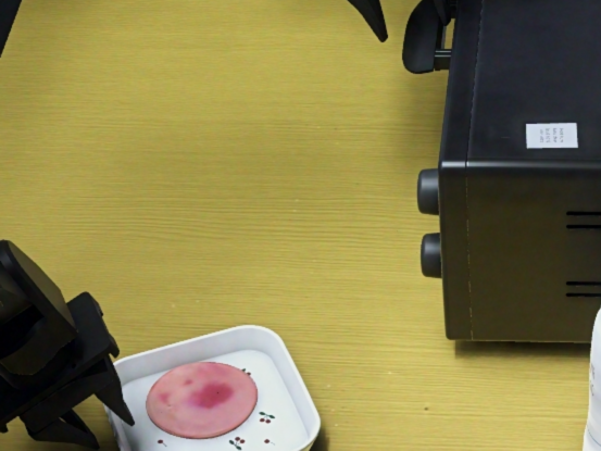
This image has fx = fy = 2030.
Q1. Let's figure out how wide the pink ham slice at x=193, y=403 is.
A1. About 0.3 feet.

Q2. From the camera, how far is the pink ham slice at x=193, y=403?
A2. Maybe 5.1 feet.

